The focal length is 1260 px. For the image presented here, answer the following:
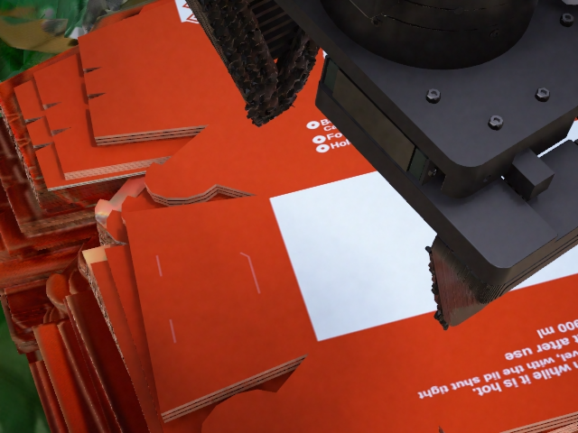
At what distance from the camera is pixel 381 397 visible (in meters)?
0.50

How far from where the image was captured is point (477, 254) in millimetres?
301

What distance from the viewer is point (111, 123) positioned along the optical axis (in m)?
0.68

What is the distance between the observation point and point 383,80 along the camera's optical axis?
305 mm

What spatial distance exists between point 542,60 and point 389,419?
0.22 meters

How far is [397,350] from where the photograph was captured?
52.1cm

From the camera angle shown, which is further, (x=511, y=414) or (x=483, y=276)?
(x=511, y=414)

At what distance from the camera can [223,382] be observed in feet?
1.71

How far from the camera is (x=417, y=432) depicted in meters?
0.49

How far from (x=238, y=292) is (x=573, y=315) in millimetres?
146

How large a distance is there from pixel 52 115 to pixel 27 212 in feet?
0.18

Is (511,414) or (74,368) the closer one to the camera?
(511,414)

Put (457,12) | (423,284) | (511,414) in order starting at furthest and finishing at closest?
(423,284)
(511,414)
(457,12)

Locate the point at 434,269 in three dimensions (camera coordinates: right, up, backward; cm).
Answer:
(3.9, -1.4, -33.3)

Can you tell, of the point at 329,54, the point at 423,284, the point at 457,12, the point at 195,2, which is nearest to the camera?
the point at 457,12

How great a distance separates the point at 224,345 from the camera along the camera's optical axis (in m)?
0.54

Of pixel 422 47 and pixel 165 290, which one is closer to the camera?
pixel 422 47

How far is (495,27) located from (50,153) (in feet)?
1.40

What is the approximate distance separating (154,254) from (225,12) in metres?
0.24

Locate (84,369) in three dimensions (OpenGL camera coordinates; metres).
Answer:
(-0.100, -0.075, -0.616)

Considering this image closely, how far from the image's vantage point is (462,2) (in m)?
0.29

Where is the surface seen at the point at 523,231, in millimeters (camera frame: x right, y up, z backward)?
(57, -4, -305)

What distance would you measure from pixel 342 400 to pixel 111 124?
24.3 cm
